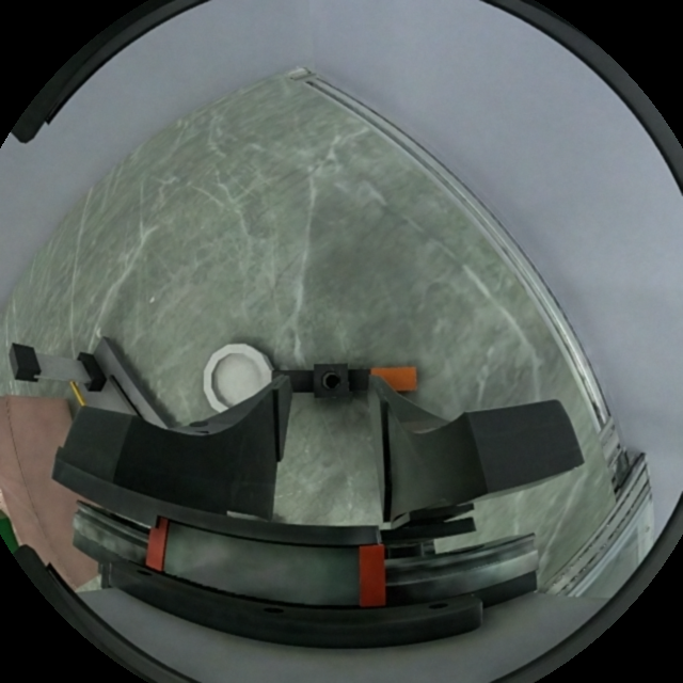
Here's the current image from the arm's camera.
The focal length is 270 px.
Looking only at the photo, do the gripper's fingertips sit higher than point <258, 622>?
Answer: Yes.
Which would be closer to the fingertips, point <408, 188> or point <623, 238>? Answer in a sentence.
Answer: The fingertips lie closer to one of point <408, 188> and point <623, 238>: point <408, 188>.
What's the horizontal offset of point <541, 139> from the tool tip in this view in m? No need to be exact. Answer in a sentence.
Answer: The lateral shift required before the jaws line up with point <541, 139> is 0.17 meters right.
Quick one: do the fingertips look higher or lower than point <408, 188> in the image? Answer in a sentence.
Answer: In the image, the fingertips appear lower than point <408, 188>.
